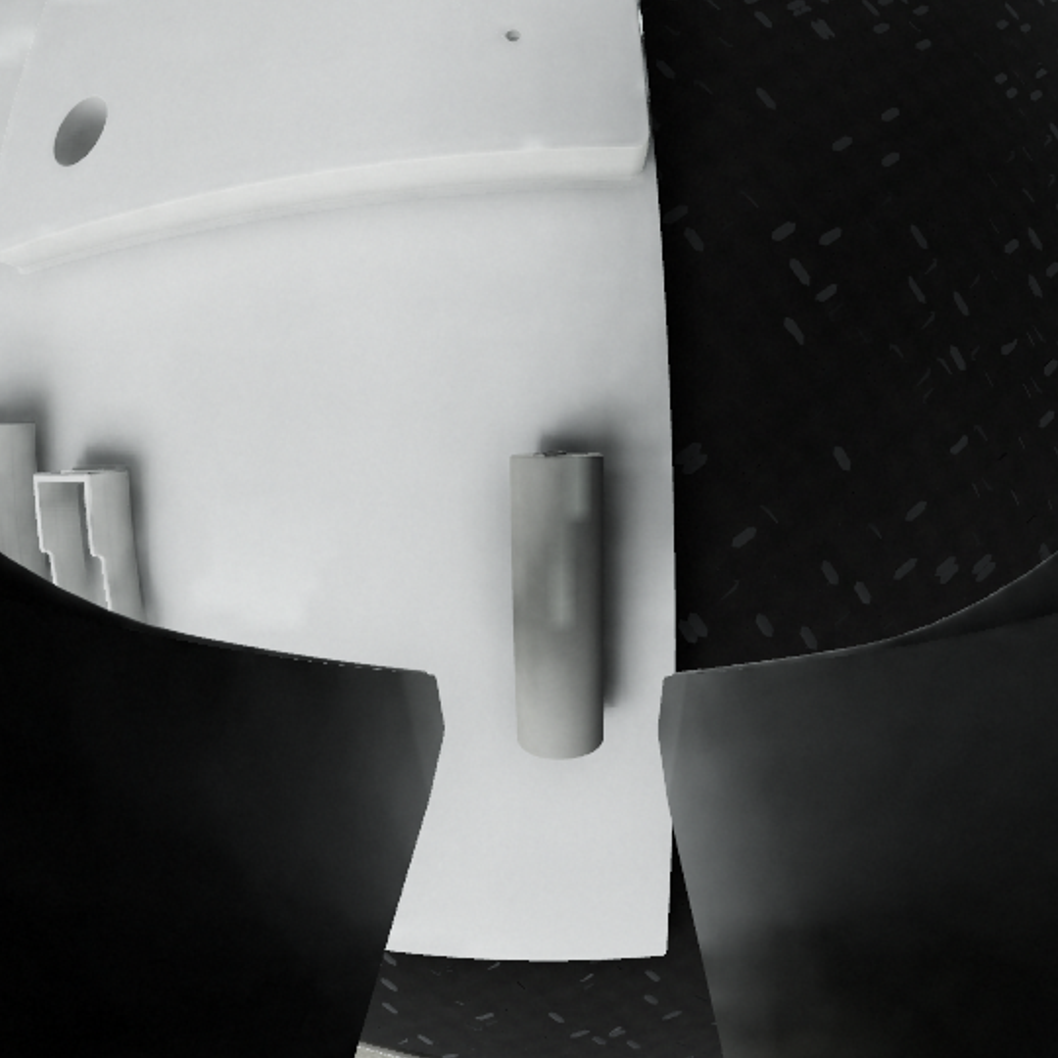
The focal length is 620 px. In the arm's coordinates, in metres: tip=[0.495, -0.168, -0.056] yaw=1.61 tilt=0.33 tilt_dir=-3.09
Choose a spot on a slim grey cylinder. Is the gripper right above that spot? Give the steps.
Slim grey cylinder: pixel (559, 698)
Spot straight below the gripper: (552, 681)
Offset right in the image ≈ 0.002 m
Offset up in the image ≈ -0.003 m
Image right, in the arm's axes = (cos(yaw), sin(yaw)) = (cos(1.61), sin(1.61)) = (-0.039, 0.999)
Image up, in the arm's axes = (-sin(yaw), cos(yaw)) = (-0.999, -0.039)
Move = offset right · image right + offset up · image up = 0.002 · (-0.039, 0.999) + (-0.003) · (-0.999, -0.039) = (0.003, 0.002) m
Goal = tip + move = (0.495, -0.168) + (0.003, 0.002) = (0.498, -0.166) m
Distance to move = √(0.003² + 0.002²) = 0.004 m
Lined up (within 0.02 m)? 0.004 < 0.02, so yes
